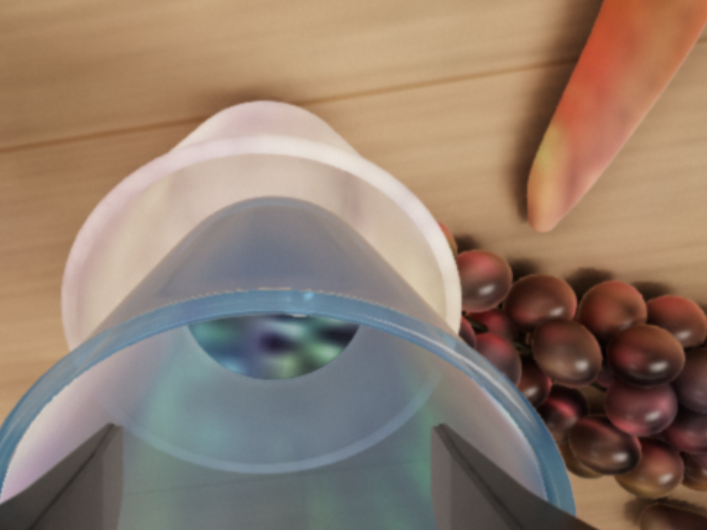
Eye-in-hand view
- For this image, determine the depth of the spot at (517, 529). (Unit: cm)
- 8.9 centimetres
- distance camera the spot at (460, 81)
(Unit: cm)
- 22.8 centimetres
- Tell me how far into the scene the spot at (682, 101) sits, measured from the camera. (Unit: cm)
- 23.9 centimetres
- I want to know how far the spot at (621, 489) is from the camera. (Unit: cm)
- 32.4 centimetres
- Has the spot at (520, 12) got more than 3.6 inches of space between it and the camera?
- Yes
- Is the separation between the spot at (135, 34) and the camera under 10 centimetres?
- No
